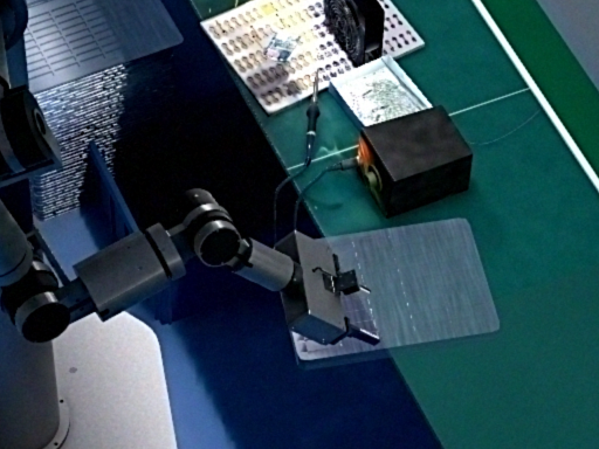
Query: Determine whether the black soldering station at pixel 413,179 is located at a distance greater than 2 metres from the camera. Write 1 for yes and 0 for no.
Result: 1
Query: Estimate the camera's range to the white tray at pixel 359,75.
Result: approximately 4.25 metres
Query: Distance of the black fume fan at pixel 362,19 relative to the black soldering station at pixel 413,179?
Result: approximately 0.33 metres
